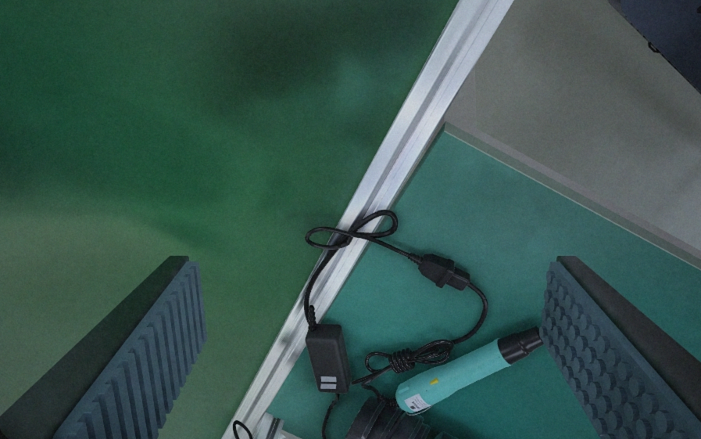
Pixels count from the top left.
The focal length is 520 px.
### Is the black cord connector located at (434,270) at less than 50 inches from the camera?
yes

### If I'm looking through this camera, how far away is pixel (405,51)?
19 inches

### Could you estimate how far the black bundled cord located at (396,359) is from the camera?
27 inches

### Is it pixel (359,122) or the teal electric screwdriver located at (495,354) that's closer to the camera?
pixel (359,122)

